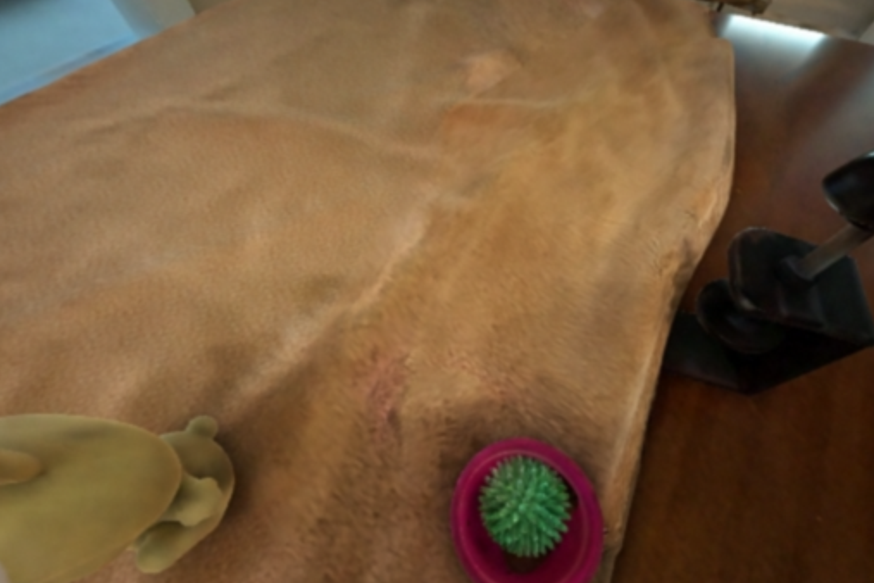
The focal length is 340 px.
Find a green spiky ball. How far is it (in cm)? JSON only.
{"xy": [535, 497], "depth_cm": 13.6}
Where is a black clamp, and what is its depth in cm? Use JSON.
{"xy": [745, 328], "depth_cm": 16.9}
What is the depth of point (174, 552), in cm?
12.6
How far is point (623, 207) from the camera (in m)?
0.236
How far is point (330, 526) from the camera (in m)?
0.160
